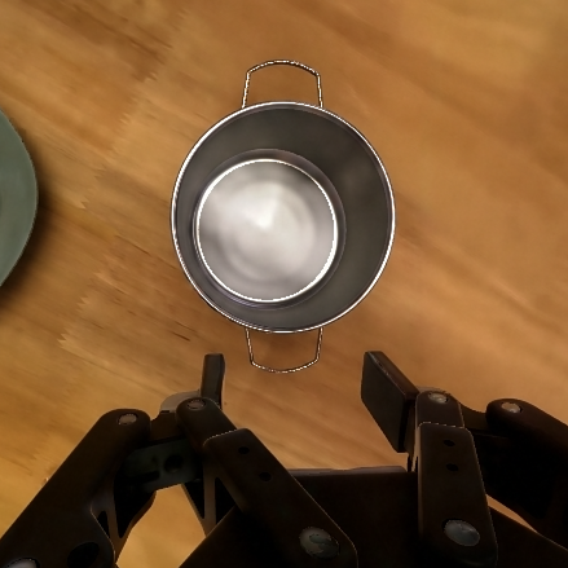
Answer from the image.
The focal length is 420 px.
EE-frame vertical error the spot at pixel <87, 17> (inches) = up: 6
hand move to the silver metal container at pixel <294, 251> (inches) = right: 1, up: 1, forward: 3
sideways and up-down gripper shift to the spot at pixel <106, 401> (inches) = left: 4, down: 2
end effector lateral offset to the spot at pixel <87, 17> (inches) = left: 4
